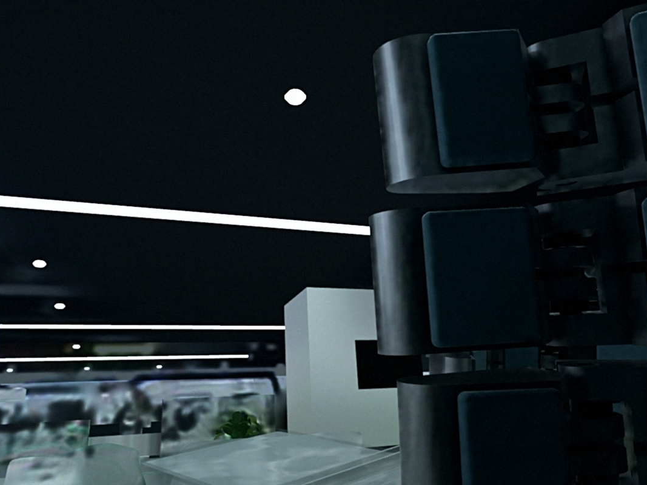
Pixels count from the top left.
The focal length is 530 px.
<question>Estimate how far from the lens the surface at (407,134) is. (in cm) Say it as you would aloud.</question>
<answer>Nine centimetres.</answer>
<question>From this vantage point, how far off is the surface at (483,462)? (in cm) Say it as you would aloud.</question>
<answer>Eight centimetres.</answer>
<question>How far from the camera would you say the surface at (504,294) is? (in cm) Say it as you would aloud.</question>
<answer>Nine centimetres.</answer>
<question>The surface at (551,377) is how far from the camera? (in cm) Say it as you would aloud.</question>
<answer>Nine centimetres.</answer>
